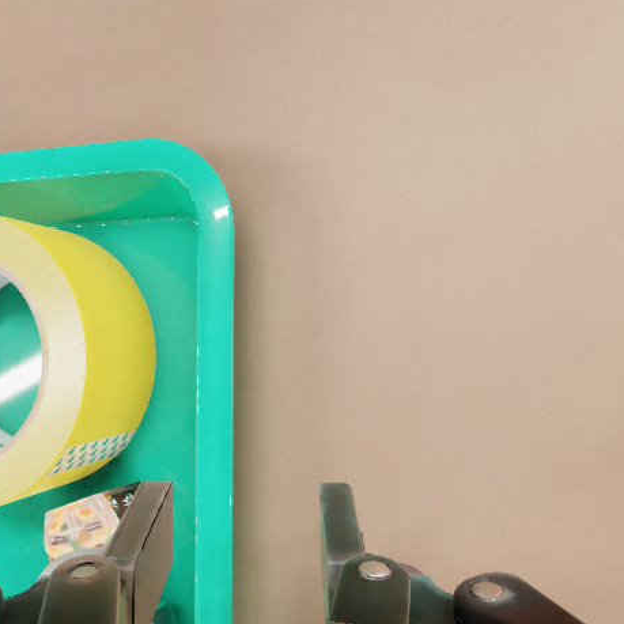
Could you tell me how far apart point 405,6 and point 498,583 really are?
217mm
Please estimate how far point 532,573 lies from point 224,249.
157mm
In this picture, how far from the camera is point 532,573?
239mm
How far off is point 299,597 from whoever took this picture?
262mm
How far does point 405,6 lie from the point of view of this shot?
258mm
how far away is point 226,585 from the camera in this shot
234mm
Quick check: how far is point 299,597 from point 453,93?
200mm
